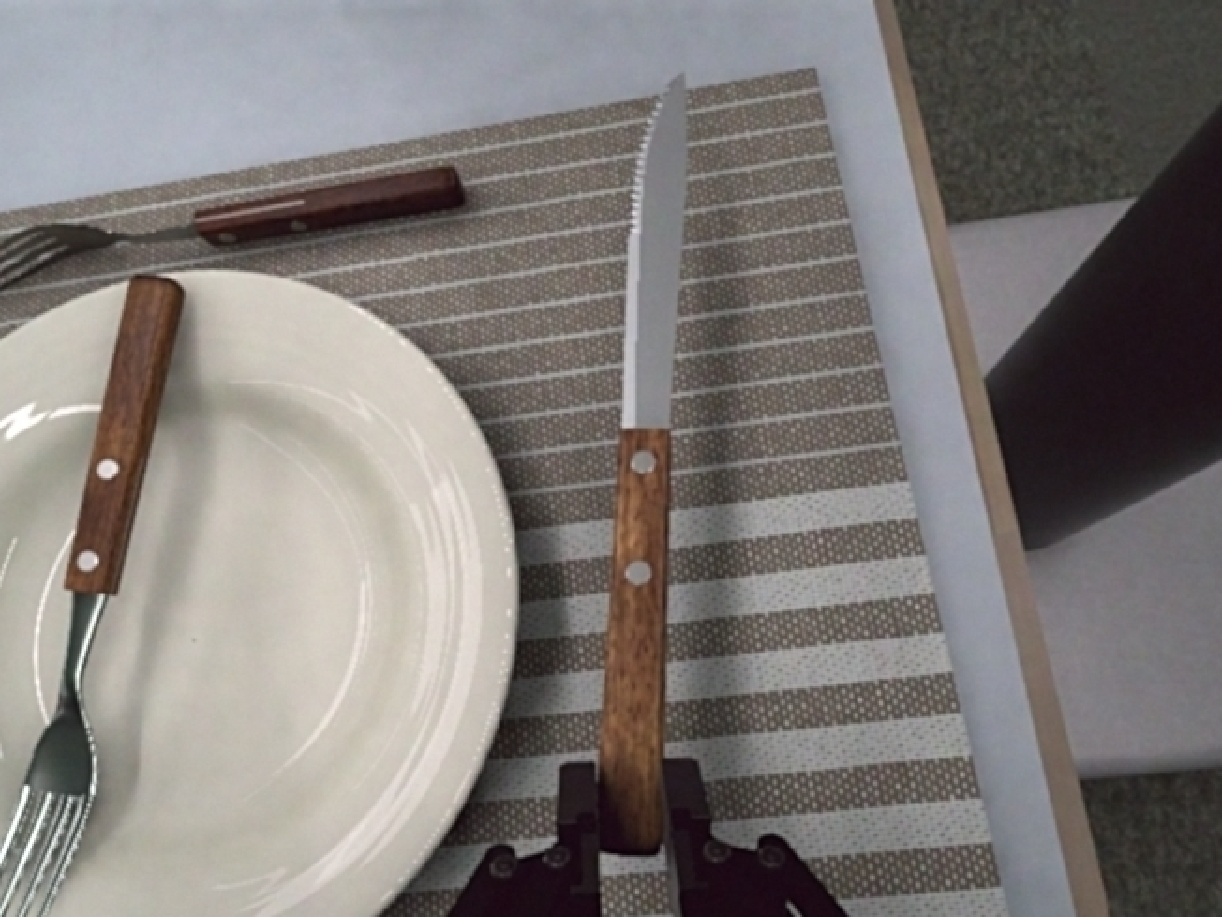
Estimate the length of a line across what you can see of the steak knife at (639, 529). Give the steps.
Physical size ≈ 19.7 cm
Edge pixels: (628, 856), (655, 103)
Size in the image = √((655 - 628)² + (856 - 103)²) = 753 px
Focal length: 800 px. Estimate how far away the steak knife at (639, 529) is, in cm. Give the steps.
Distance = focal length × physical size / size in the image = 800 × 19.7 / 753 = 20.9 cm
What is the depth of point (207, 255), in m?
0.29
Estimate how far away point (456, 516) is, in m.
0.23
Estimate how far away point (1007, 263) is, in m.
0.69
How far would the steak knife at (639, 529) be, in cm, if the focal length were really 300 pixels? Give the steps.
Distance = focal length × physical size / size in the image = 300 × 19.7 / 753 = 7.8 cm
